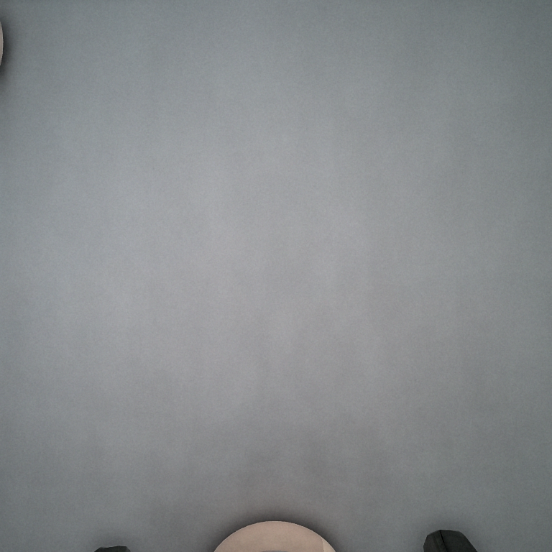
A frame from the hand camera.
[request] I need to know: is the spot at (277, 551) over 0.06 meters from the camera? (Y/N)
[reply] Y
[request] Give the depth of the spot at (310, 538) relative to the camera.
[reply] 0.102 meters
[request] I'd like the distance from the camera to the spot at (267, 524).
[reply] 0.104 meters
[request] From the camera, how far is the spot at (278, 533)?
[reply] 0.101 meters
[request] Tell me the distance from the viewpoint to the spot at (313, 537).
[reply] 0.103 meters
